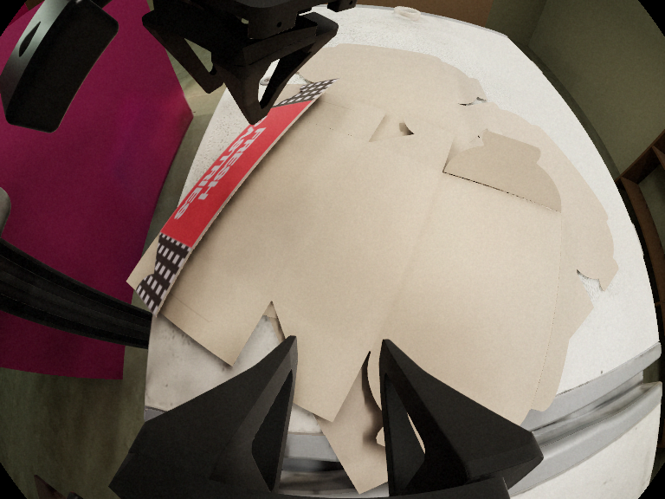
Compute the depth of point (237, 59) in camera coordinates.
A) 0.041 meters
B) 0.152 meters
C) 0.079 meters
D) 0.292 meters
C
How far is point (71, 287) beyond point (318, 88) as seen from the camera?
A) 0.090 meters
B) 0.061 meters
B
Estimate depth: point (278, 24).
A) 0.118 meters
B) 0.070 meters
B
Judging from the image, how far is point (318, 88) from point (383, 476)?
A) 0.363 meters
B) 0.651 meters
A
